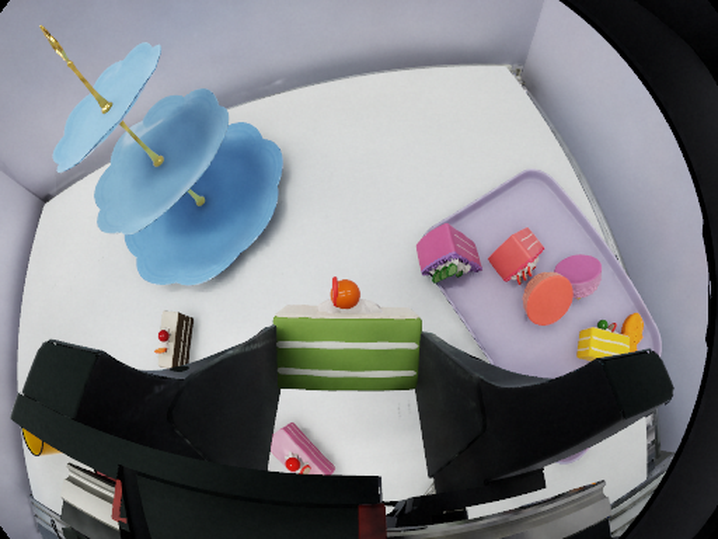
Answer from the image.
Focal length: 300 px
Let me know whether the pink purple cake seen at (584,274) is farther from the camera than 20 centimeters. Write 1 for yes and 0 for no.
1
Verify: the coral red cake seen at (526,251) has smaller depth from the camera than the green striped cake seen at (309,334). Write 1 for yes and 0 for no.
0
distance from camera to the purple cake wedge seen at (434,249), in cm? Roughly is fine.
28 centimeters
